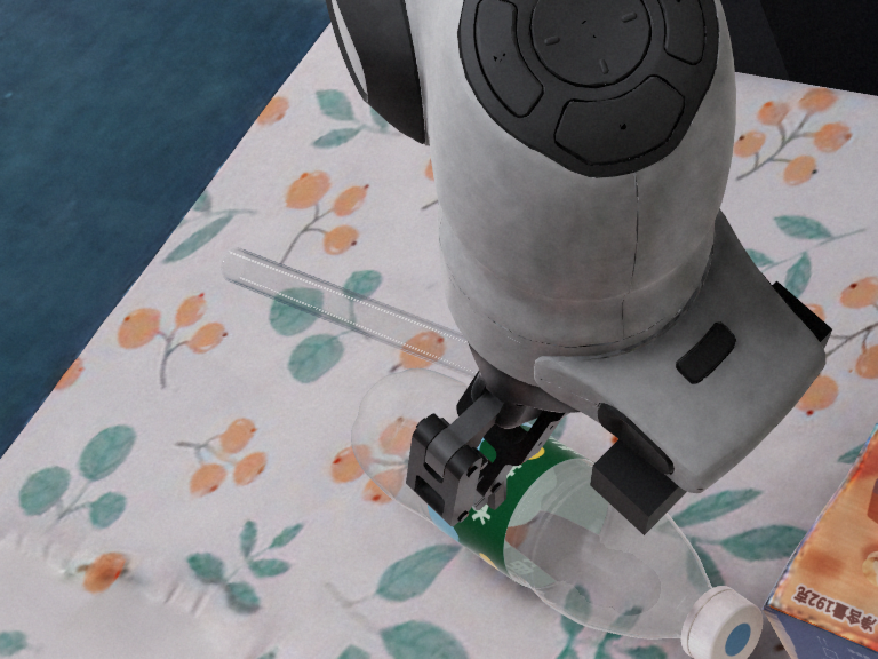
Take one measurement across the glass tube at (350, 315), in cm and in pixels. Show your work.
Real span: about 1.9 cm
Opposite edges: (345, 328), (359, 294)
Span in the image = sqrt((359 - 345)^2 + (328 - 294)^2) = 37 px
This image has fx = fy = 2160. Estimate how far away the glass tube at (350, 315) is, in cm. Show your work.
Distance = focal length * real span / span in the image = 2160 * 1.9 / 37 = 110.9 cm
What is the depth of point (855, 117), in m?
1.10
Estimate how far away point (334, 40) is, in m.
1.30
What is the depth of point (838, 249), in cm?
104.6
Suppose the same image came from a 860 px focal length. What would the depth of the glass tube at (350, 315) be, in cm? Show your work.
Distance = focal length * real span / span in the image = 860 * 1.9 / 37 = 44.2 cm
